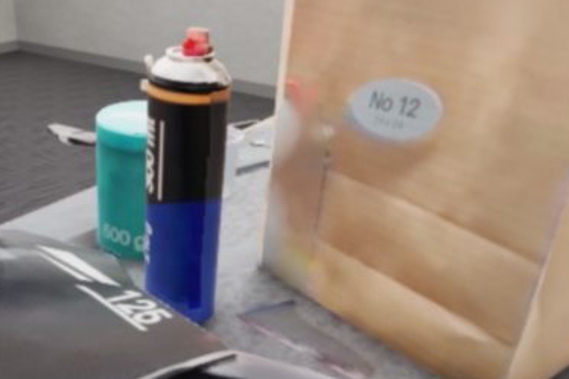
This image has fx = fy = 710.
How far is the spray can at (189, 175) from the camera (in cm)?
54.4
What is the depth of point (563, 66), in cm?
40.3
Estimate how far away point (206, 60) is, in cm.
49.4
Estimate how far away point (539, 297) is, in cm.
50.9
